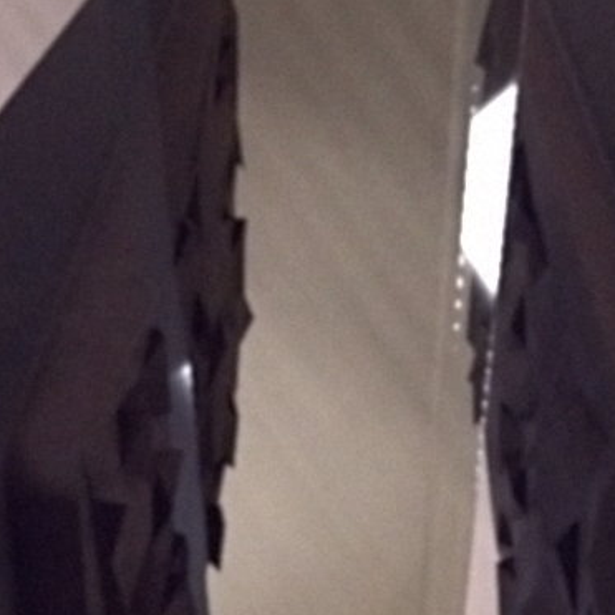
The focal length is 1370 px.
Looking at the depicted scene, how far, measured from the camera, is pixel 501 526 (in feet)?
0.216

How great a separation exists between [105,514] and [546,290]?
0.066 feet

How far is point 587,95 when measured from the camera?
5.7 cm

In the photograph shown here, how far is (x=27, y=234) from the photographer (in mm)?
46

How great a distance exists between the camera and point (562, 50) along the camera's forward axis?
0.062 m

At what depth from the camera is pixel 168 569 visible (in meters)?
0.055

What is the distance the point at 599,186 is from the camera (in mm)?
51

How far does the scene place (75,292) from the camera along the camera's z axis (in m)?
0.044

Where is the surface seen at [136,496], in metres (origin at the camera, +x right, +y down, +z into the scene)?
(-0.005, 0.006, 0.044)

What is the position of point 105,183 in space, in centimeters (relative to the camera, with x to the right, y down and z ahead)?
(-0.7, -0.5, 5.1)

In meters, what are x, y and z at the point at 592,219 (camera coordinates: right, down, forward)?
(0.010, -0.003, 0.048)

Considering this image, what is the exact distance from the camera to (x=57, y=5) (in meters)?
0.168

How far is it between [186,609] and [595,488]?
0.022 m

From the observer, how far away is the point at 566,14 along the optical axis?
66 millimetres
